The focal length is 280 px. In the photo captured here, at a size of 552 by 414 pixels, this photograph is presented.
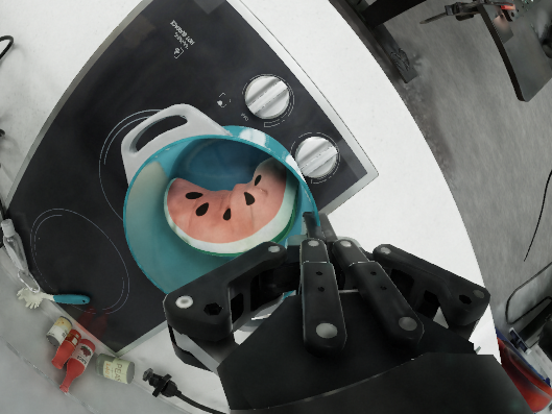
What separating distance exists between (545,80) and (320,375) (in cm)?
71.4

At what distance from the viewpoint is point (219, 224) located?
183 mm

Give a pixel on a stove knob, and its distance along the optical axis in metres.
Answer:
(308,161), 0.262 metres

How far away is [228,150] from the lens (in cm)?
21.2

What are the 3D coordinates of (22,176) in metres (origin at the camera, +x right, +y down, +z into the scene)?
(-0.330, -0.039, 0.261)

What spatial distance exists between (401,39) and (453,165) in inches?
25.88

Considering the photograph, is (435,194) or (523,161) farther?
(523,161)

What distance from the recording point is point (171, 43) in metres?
0.226

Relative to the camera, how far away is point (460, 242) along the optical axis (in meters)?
0.332

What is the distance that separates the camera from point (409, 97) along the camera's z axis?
3.561 feet

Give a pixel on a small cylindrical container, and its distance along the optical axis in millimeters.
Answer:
(57,339), 316 millimeters

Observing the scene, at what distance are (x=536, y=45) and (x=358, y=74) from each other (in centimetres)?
51.3

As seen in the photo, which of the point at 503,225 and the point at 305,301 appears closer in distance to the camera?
the point at 305,301

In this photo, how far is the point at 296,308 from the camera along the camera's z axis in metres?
0.090

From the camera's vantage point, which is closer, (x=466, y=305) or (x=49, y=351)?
(x=466, y=305)

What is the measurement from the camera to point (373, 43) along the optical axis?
3.265 ft

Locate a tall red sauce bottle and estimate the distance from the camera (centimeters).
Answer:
(84, 355), 34.5 centimeters

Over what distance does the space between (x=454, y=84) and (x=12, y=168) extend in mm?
1539

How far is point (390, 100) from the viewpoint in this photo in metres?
0.261

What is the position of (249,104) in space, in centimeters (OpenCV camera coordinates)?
(-2.3, -9.2, 24.1)
